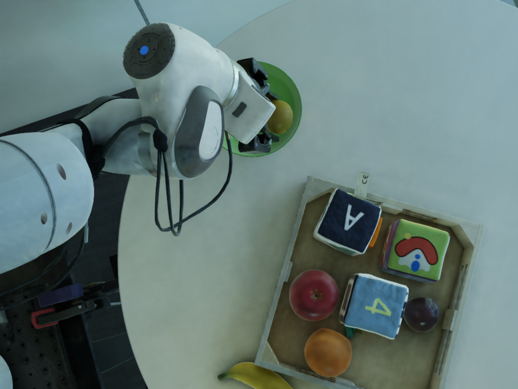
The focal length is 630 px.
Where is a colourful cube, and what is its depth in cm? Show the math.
Pixel: (422, 250)
Edges: (384, 243), (444, 258)
Size in pixels = √((444 − 384)² + (258 − 243)²) = 62 px
Actual size ≈ 9.2 cm
Depth = focal length × actual size ÷ size in pixels = 630 × 9.2 ÷ 62 = 93.5 cm
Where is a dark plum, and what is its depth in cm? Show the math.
Pixel: (420, 309)
Edges: (421, 297), (421, 331)
Size in pixels = 331 − 297 = 34 px
Actual size ≈ 5.2 cm
Depth = focal length × actual size ÷ size in pixels = 630 × 5.2 ÷ 34 = 96.4 cm
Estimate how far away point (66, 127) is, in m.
0.714
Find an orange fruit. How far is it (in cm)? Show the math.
Pixel: (332, 345)
Edges: (306, 342), (349, 364)
Size in pixels = √((349 − 306)² + (364 − 342)²) = 48 px
Actual size ≈ 7.0 cm
Depth = focal length × actual size ÷ size in pixels = 630 × 7.0 ÷ 48 = 91.9 cm
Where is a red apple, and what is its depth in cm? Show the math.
Pixel: (315, 286)
Edges: (314, 269), (314, 321)
Size in pixels = 321 − 269 = 52 px
Actual size ≈ 7.6 cm
Depth = focal length × actual size ÷ size in pixels = 630 × 7.6 ÷ 52 = 92.1 cm
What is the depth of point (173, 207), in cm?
103.6
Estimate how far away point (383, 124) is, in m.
1.046
